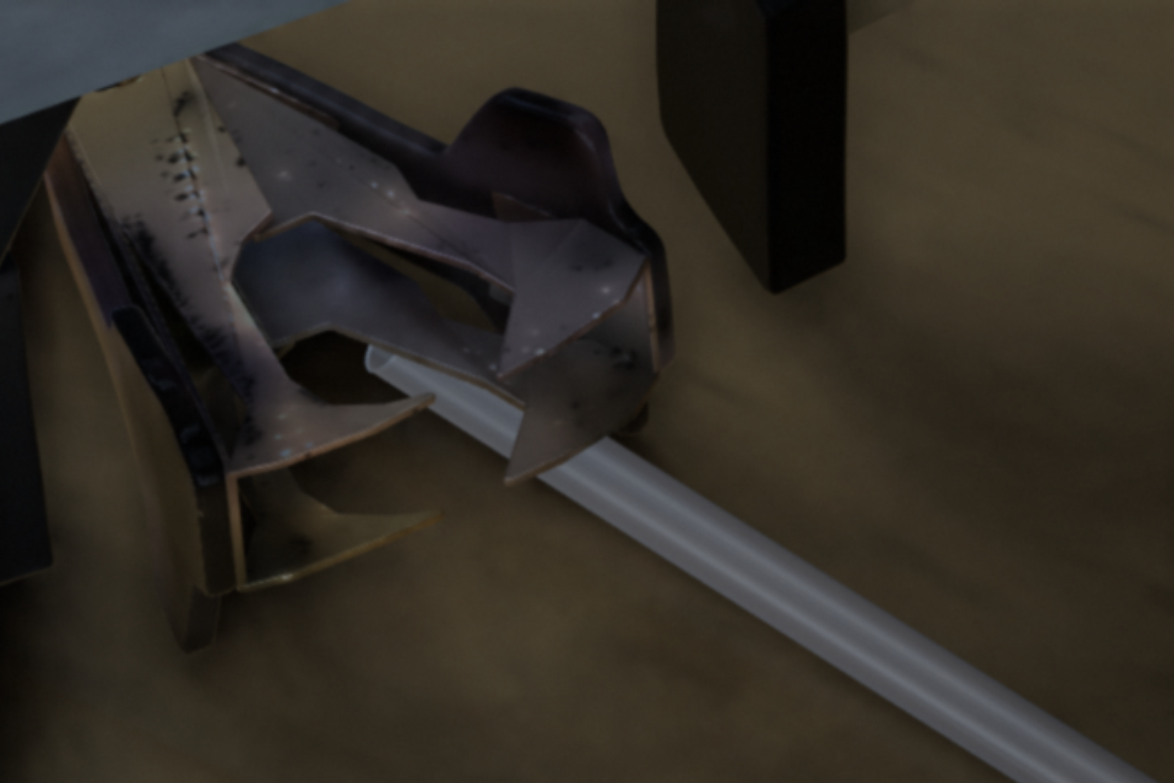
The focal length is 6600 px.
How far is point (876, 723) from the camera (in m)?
0.52
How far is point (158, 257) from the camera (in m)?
0.53
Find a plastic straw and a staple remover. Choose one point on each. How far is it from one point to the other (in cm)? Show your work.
Plastic straw: pixel (946, 709), depth ≈ 51.7 cm
Staple remover: pixel (214, 239), depth ≈ 52.8 cm
Difference in the image plane ≈ 6.8 cm
Depth difference = 52.8 − 51.7 = 1.1 cm
Straight-line distance = √(difference in the image plane² + depth difference²) = √(6.8² + 1.1²) = 6.9 cm
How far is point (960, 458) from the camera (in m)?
0.54
